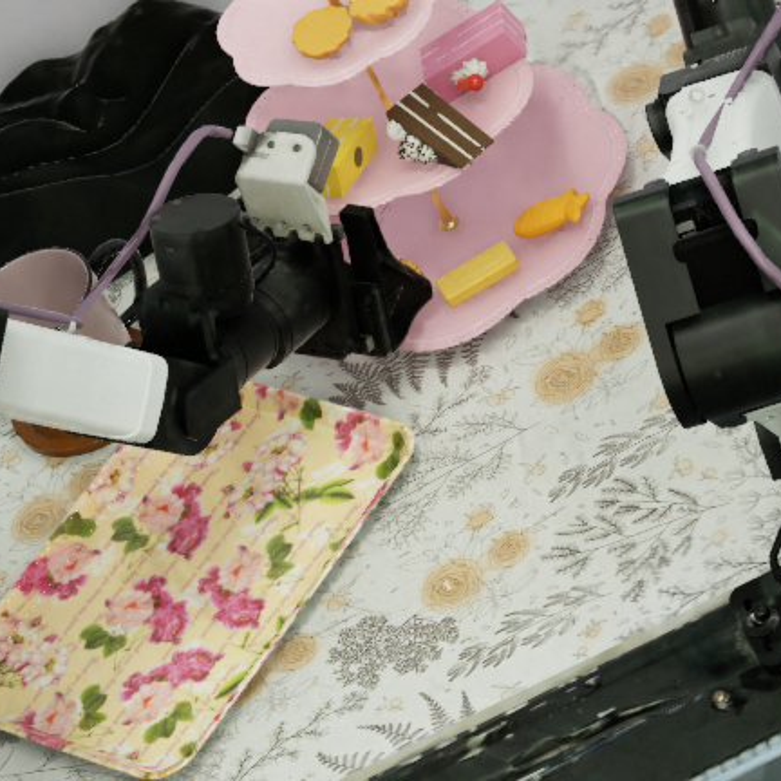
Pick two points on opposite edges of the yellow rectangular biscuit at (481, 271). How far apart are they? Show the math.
Physical size ~ 5.3 cm
Edge pixels: (443, 295), (513, 253)
Apparent size = sqrt((513 - 443)**2 + (295 - 253)**2) = 82 px
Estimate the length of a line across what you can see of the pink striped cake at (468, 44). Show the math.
Physical size ~ 4.2 cm
Edge pixels: (456, 25), (489, 78)
Apparent size = sqrt((489 - 456)**2 + (78 - 25)**2) = 62 px
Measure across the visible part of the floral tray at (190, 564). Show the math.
Physical size ~ 29.3 cm
Edge pixels: (47, 745), (308, 396)
Apparent size = sqrt((308 - 47)**2 + (745 - 396)**2) = 436 px
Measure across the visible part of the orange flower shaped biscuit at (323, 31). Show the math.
Physical size ~ 4.0 cm
Edge pixels: (294, 46), (351, 18)
Apparent size = sqrt((351 - 294)**2 + (46 - 18)**2) = 64 px
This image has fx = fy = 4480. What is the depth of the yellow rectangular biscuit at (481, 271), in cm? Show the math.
Depth = focal length * physical size / apparent size = 4480 * 5.3 / 82 = 289.6 cm
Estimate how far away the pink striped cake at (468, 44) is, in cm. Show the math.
Depth = focal length * physical size / apparent size = 4480 * 4.2 / 62 = 303.5 cm
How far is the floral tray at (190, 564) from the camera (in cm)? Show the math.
Depth = focal length * physical size / apparent size = 4480 * 29.3 / 436 = 301.1 cm
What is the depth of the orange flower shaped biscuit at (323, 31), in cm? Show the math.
Depth = focal length * physical size / apparent size = 4480 * 4.0 / 64 = 280.0 cm
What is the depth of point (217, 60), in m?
3.13
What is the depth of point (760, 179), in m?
2.30
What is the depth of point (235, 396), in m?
2.74
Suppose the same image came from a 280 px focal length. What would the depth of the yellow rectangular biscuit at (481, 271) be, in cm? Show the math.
Depth = focal length * physical size / apparent size = 280 * 5.3 / 82 = 18.1 cm
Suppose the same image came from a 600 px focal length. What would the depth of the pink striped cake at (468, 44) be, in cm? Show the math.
Depth = focal length * physical size / apparent size = 600 * 4.2 / 62 = 40.6 cm
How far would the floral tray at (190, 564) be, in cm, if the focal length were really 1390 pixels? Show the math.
Depth = focal length * physical size / apparent size = 1390 * 29.3 / 436 = 93.4 cm
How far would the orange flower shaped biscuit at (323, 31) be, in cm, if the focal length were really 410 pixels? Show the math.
Depth = focal length * physical size / apparent size = 410 * 4.0 / 64 = 25.6 cm
